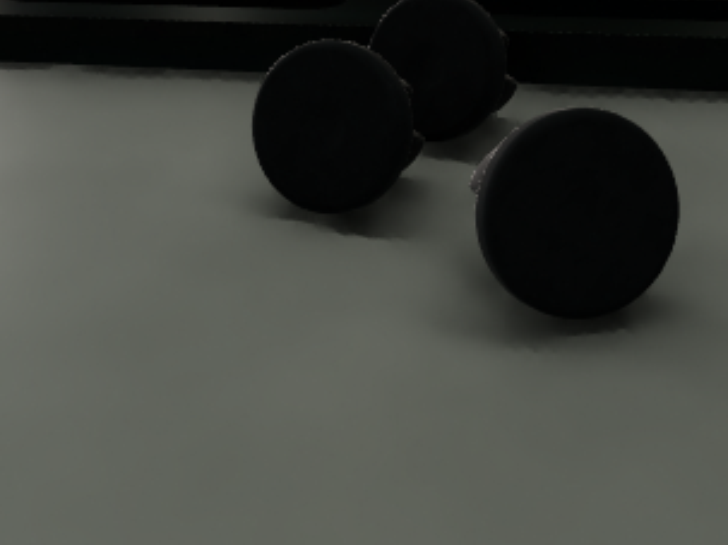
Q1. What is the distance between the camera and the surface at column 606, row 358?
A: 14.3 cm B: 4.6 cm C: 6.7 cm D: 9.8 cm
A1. D

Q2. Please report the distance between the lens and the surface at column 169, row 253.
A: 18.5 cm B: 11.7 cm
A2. B

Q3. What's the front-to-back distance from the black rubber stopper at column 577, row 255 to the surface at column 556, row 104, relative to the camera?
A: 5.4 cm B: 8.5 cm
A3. A

